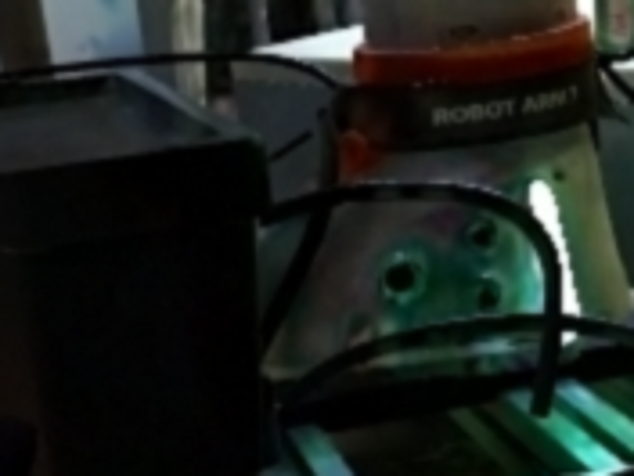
(1) please estimate depth for the point at <466, 456>
(Unit: centimeters) Use a full sentence.
Solution: Measured from the camera, the point at <466, 456> is 86.3 cm away.
(2) i need the depth for the point at <113, 311>
(Unit: centimeters) Use a full sentence.
Solution: The point at <113, 311> lies at roughly 71.7 cm from the camera.
(3) Out of the point at <318, 409> and the point at <135, 189>, which is closer in? Use a full sentence.
Solution: Of the point at <318, 409> and the point at <135, 189>, the lower depth value goes to the point at <135, 189>.
(4) What is the distance between the camera and the point at <315, 41>, in centimeters? Use a full sentence.
Solution: The point at <315, 41> has a depth from the camera of 187.4 cm.
(5) What is the distance between the camera and the point at <185, 423>, in centimeters? Use a full sentence.
Solution: The camera is separated from the point at <185, 423> by 73.6 cm.
